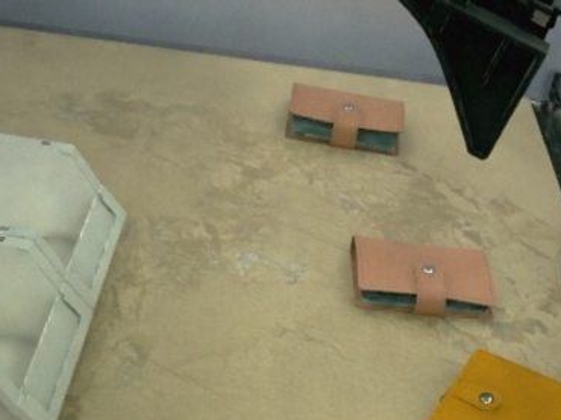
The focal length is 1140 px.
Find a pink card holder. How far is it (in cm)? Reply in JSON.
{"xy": [438, 293], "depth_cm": 84.8}
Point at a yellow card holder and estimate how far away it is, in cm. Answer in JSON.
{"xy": [495, 411], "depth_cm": 75.5}
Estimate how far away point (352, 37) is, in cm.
119.4
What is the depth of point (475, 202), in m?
1.003
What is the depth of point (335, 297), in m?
0.859
